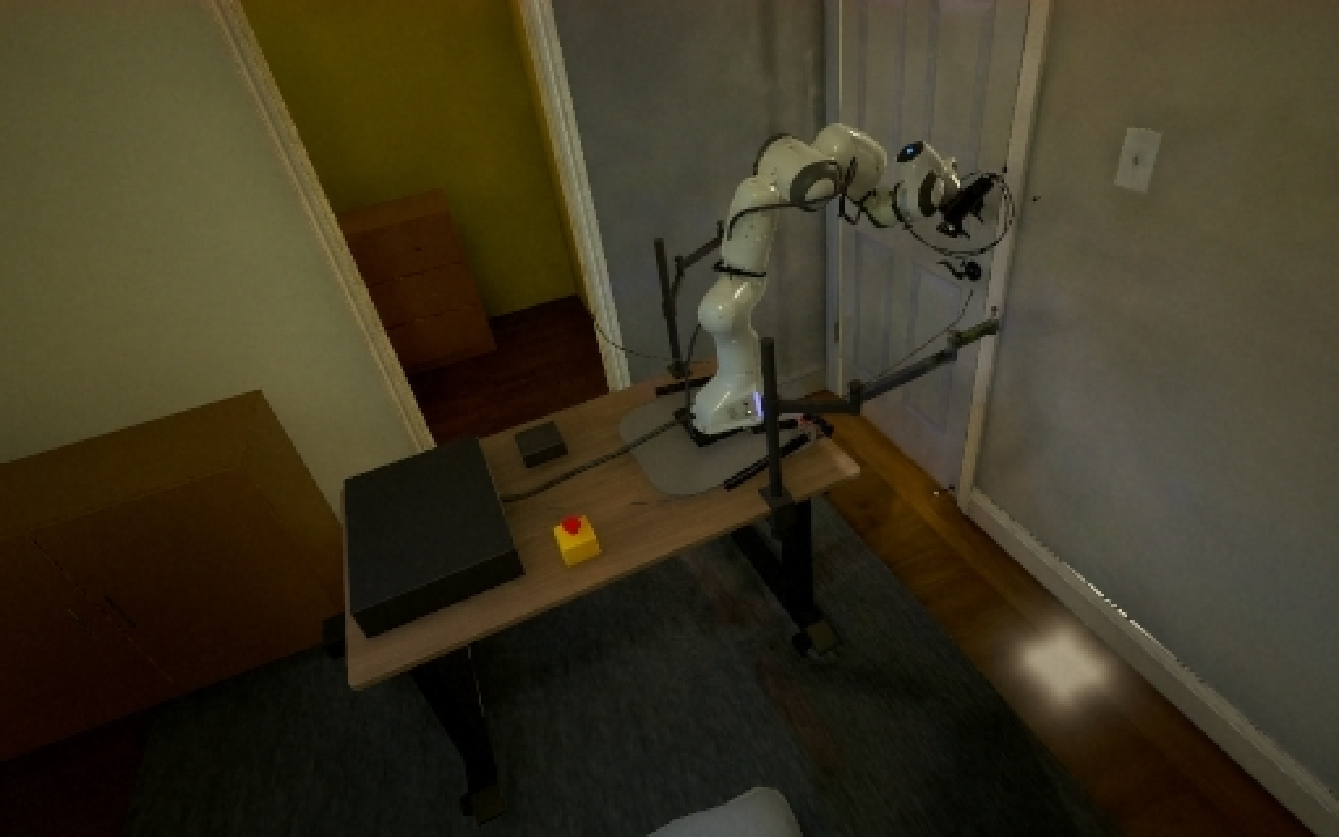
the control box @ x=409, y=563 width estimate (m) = 0.3
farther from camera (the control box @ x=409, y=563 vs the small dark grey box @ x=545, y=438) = small dark grey box
